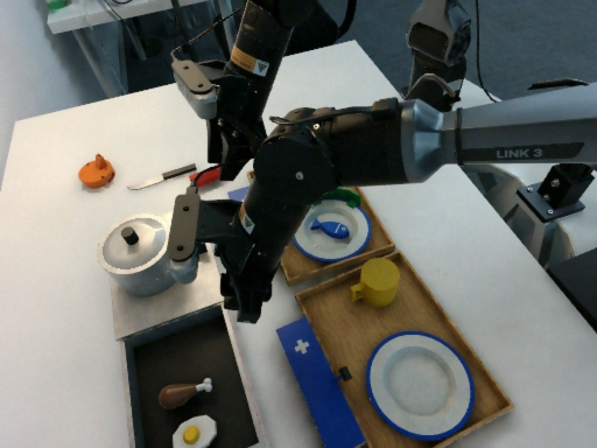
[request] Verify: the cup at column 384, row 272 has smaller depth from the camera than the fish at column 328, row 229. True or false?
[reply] True.
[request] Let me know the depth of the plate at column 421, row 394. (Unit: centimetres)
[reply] About 47.0 centimeters.
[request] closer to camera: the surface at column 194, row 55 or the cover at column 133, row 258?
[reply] The cover at column 133, row 258.
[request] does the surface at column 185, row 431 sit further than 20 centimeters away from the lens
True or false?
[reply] True.
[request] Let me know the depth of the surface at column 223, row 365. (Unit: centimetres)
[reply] About 49.7 centimeters.
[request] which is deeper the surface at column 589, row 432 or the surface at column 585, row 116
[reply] The surface at column 589, row 432.
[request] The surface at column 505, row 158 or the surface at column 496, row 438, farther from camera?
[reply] The surface at column 496, row 438.
